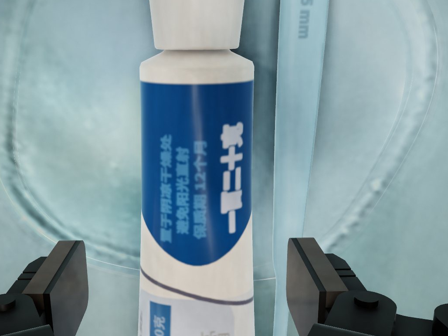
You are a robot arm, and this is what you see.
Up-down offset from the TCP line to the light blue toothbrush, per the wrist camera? Up 0.077 metres.
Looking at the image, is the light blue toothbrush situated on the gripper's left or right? Right.
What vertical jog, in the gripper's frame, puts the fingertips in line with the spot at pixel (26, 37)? Up 0.067 metres.
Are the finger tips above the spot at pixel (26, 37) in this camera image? No.
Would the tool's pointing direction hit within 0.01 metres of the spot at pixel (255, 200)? No.
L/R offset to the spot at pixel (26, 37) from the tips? Left 0.058 metres.
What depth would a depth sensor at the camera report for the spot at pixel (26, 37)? 0.184 metres.
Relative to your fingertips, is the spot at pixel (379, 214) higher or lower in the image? Higher.
